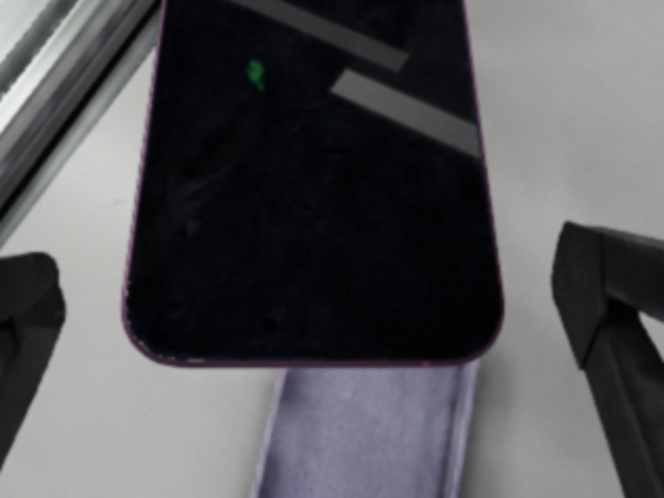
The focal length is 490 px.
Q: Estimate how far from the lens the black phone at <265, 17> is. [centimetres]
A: About 10.7 centimetres.
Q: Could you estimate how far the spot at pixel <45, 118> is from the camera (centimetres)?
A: About 21.7 centimetres.
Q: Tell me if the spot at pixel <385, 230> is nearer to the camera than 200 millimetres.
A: Yes.
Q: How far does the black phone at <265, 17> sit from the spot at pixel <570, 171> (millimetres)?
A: About 168 millimetres.
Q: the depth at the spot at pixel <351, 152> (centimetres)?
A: About 10.0 centimetres.
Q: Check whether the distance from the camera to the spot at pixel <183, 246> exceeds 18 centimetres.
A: No.
